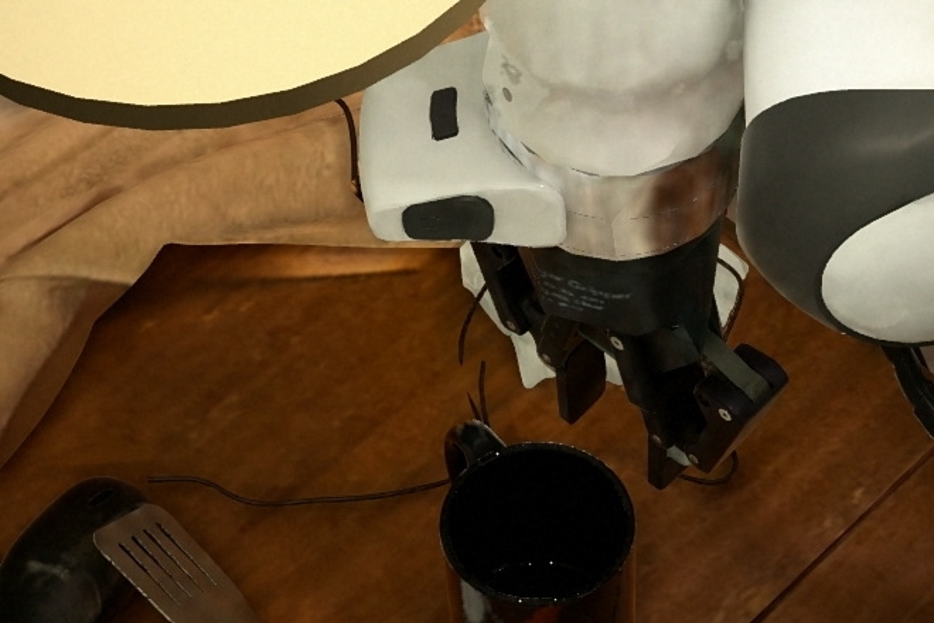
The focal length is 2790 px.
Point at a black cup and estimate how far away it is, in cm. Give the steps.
Location: (558, 537)
Edges: (441, 549), (635, 549)
Apparent span = 635 - 441 = 194 px
Physical span ≈ 8.1 cm
Depth = focal length × physical span / apparent span = 2790 × 8.1 / 194 = 116.5 cm
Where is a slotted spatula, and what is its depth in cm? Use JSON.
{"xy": [217, 596], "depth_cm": 125.8}
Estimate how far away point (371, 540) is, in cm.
129.3
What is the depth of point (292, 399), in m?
1.340
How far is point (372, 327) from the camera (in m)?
1.364
